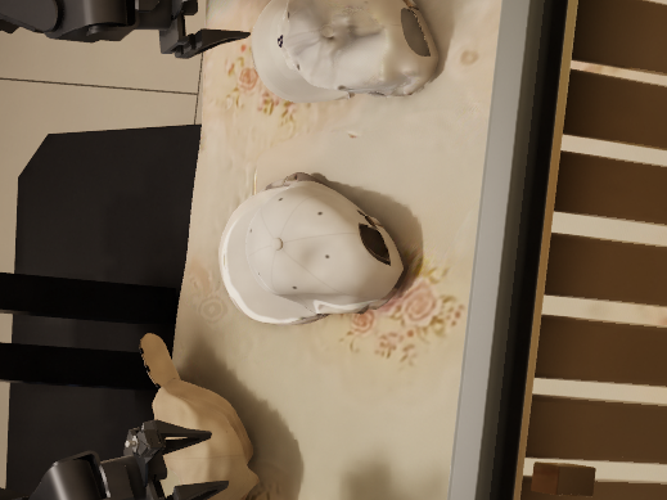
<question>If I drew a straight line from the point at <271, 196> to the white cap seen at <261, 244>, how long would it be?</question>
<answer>Close to 13 cm.</answer>
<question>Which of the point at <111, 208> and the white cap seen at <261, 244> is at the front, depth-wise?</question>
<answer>The white cap seen at <261, 244>, it seems.</answer>
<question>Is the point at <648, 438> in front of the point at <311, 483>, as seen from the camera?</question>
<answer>yes</answer>
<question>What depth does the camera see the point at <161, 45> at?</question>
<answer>The camera is 422 cm from the point at <161, 45>.</answer>
